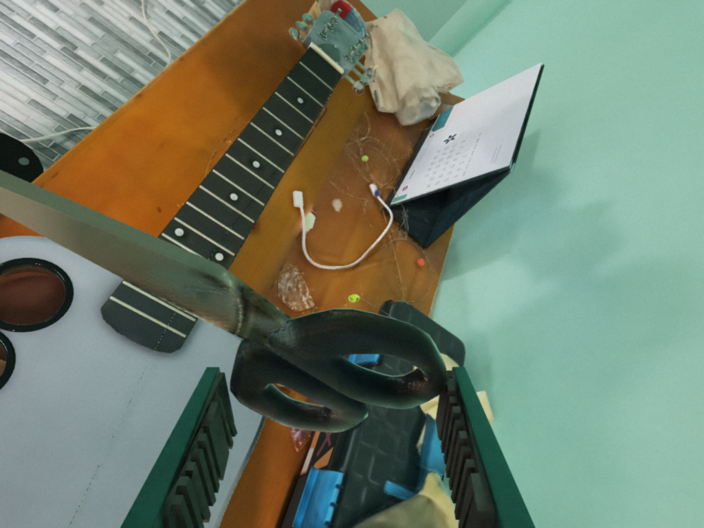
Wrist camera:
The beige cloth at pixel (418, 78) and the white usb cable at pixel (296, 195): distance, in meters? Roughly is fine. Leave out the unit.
0.28

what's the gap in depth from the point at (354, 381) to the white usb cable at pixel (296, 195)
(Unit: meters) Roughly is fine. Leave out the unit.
0.38

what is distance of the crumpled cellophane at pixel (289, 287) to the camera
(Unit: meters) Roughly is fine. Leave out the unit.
0.46

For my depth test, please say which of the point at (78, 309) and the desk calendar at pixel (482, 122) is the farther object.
desk calendar at pixel (482, 122)

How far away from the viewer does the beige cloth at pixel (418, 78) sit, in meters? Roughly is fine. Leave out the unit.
0.61

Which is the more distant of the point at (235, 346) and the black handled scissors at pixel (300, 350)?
point at (235, 346)

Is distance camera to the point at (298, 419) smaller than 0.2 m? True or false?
True.

